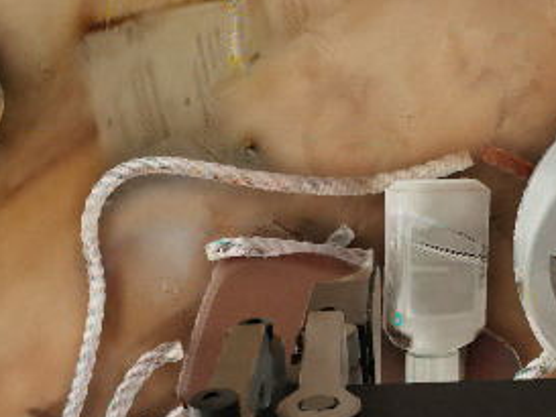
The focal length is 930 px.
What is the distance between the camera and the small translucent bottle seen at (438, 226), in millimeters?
About 298 mm
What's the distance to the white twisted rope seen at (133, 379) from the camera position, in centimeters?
About 30.9 cm
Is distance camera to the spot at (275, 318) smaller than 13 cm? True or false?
False
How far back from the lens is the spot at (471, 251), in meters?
About 0.300 m
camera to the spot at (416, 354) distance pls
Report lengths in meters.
About 0.308 m
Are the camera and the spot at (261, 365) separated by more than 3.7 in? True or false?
True
